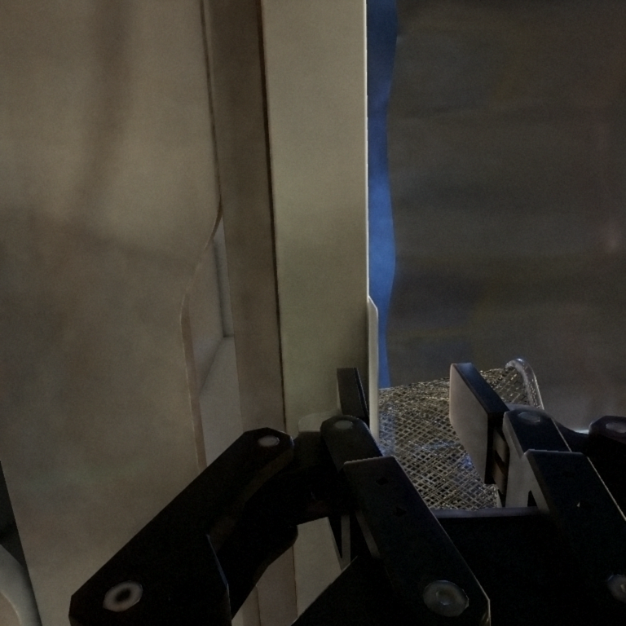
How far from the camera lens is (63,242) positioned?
0.182 metres

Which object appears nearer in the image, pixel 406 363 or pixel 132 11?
pixel 132 11

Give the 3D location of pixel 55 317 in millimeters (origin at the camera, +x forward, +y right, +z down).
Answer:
(190, -98, 2)

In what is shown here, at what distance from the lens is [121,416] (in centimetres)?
20.3

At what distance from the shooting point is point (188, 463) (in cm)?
21.0

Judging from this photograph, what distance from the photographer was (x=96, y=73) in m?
0.166

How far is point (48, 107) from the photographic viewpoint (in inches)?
6.64

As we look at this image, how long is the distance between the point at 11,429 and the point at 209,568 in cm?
16.3

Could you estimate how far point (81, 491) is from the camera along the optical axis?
21.2 centimetres

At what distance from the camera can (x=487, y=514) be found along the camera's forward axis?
0.091 m

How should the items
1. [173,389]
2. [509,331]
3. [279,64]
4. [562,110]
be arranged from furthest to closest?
1. [509,331]
2. [562,110]
3. [173,389]
4. [279,64]

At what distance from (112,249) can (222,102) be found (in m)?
0.067

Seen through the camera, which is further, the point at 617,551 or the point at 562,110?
the point at 562,110

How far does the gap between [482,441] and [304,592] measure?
0.122m

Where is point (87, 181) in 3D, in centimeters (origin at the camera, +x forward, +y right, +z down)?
(17.6, -8.0, -4.7)

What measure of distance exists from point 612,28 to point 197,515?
35.75 inches

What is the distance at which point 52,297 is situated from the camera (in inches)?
7.38

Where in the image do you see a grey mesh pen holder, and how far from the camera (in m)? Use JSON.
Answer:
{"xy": [434, 398], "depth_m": 0.355}
